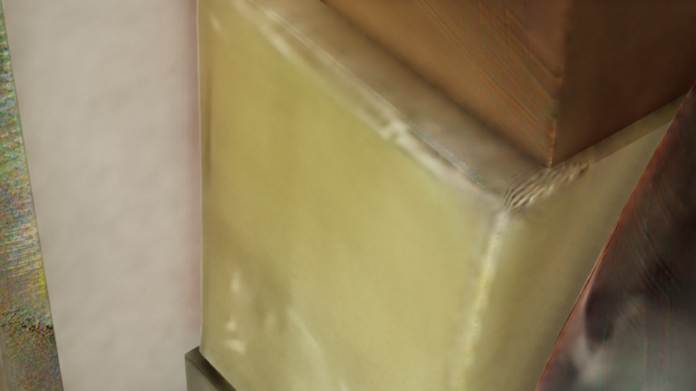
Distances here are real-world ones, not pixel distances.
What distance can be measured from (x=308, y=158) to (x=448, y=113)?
0.109 meters

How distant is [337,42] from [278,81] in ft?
0.151

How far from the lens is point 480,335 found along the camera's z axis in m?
0.961

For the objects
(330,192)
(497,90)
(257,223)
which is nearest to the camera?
(497,90)

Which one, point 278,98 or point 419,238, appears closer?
point 419,238

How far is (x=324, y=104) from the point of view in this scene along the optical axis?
3.168 ft

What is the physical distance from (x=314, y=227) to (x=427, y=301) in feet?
0.346

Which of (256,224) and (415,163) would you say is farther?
(256,224)

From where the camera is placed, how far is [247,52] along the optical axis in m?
1.014

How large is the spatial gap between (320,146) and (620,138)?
175 millimetres

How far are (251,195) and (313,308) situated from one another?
8.2 cm

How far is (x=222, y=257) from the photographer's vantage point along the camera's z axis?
115.7 centimetres

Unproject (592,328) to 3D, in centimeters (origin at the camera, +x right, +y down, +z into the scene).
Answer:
(13.6, 7.4, 94.3)

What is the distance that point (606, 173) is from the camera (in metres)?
0.939

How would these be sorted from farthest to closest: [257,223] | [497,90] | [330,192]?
[257,223], [330,192], [497,90]

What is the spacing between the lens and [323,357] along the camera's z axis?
1.097 m

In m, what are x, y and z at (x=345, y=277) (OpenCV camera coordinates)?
(-0.001, 0.050, 1.029)

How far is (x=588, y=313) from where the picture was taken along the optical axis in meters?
0.948

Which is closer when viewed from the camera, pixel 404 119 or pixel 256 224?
pixel 404 119

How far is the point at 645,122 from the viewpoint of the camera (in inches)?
37.07

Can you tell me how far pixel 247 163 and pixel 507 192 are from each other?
236 mm

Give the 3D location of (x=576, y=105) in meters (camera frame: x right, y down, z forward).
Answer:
(0.119, -0.047, 0.886)

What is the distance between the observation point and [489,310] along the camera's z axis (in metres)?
0.949
